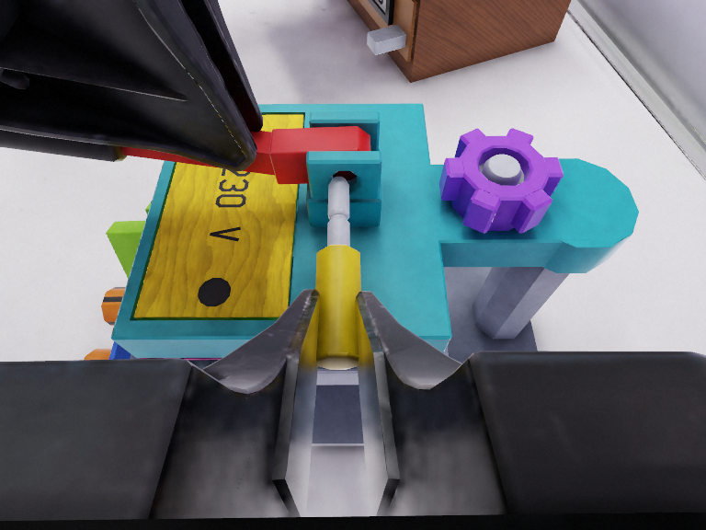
Looking at the pin at (340,297) and the star knob at (467,195), what sits nearer the lens is the pin.
The distance from the camera to point (34,312) is 0.324 m.
The z-distance from the camera to point (453,265) is 0.205 m.
Point (231,149) has a depth from the camera of 0.160 m.
The depth at point (259,192) is 0.202 m.
